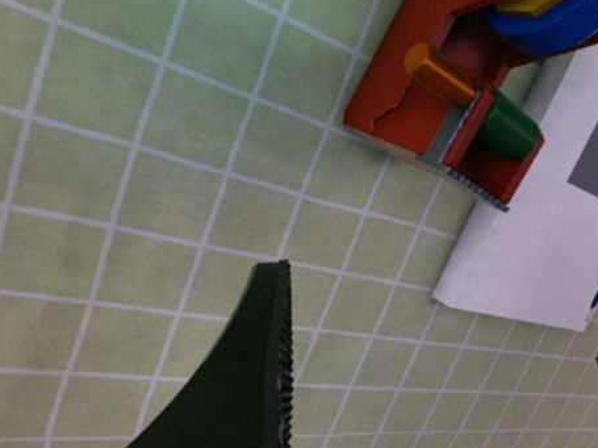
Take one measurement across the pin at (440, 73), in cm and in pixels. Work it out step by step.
Physical size ≈ 1.3 cm
Edge pixels: (429, 88), (450, 62)
Size in the image = √((450 − 429)² + (88 − 62)²) = 33 px
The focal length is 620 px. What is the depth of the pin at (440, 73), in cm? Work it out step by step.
Distance from the camera = focal length × physical size ÷ size in the image = 620 × 1.3 ÷ 33 = 24.4 cm
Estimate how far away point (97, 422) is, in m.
0.329
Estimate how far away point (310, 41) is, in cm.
30.1
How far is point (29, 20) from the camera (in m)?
0.237
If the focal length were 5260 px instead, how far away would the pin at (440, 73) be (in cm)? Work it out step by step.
Distance from the camera = focal length × physical size ÷ size in the image = 5260 × 1.3 ÷ 33 = 207.2 cm
